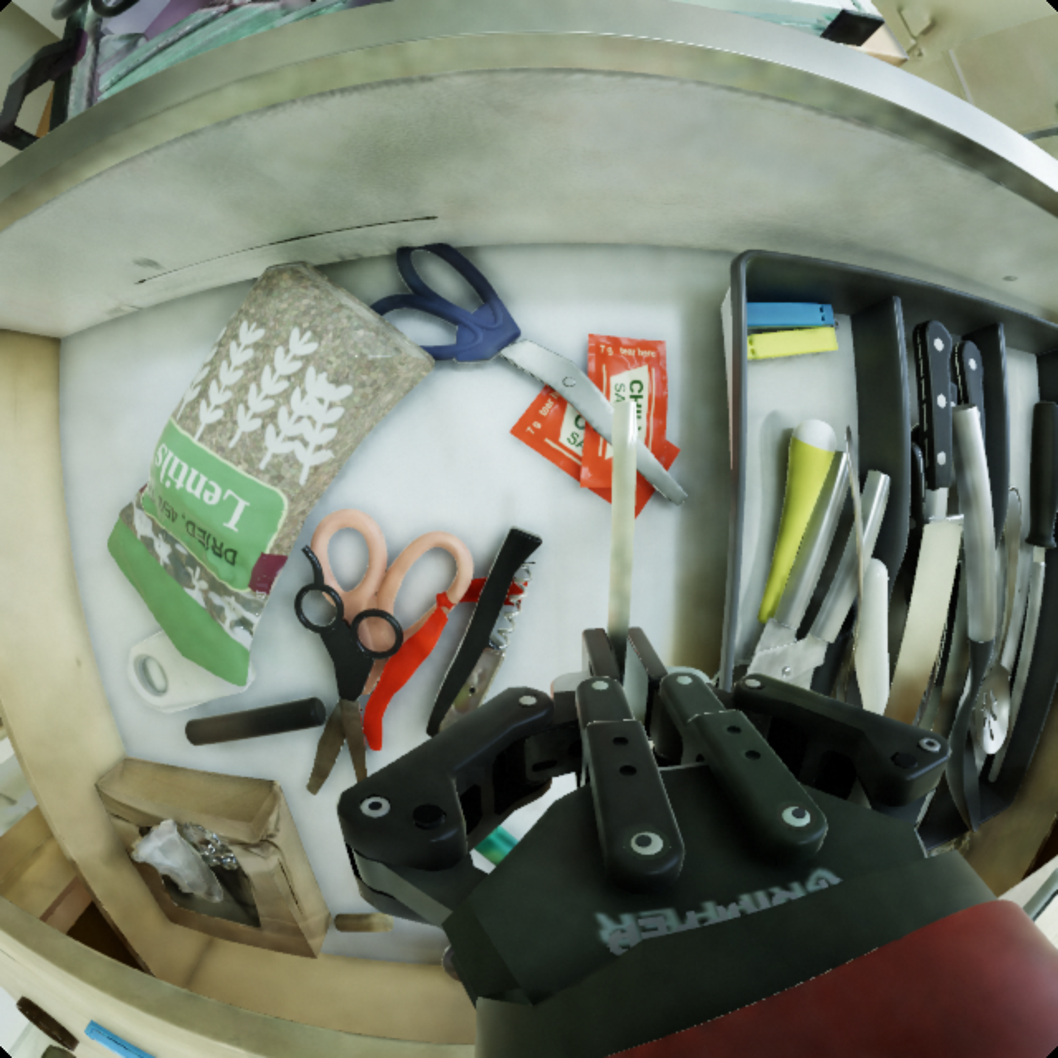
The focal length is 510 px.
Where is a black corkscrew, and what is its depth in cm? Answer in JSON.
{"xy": [465, 685], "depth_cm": 25.5}
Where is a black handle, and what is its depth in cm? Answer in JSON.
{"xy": [223, 728], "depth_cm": 25.7}
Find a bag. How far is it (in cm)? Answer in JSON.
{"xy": [207, 501], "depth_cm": 20.7}
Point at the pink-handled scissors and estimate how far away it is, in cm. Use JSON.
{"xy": [372, 581], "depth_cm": 25.3}
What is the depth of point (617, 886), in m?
0.061
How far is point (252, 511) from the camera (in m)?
0.213
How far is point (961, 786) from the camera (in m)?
0.249
